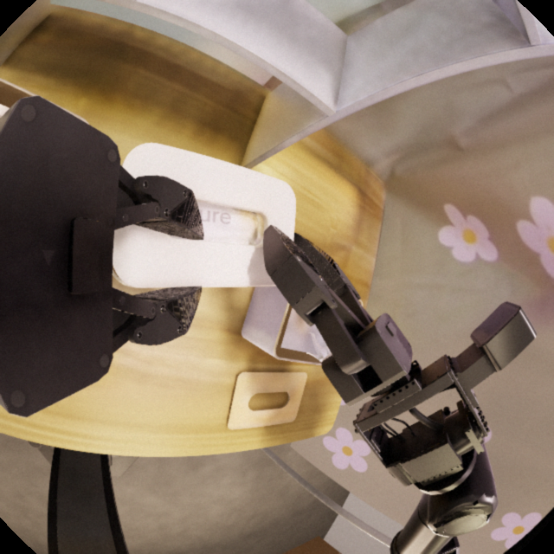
Which of the surface at (218, 21) or the surface at (410, 350) is the shorter distance from the camera?

the surface at (218, 21)

Which is nearer in depth, the surface at (421, 80) or the surface at (110, 504)?

Should be the surface at (421, 80).

Compute the depth of the surface at (331, 66) in camera coordinates. Give it in cm.

It's roughly 17.2 centimetres from the lens.

Assess if the surface at (461, 118) is at a larger distance from the camera than the surface at (392, 286). (Y/N)

N

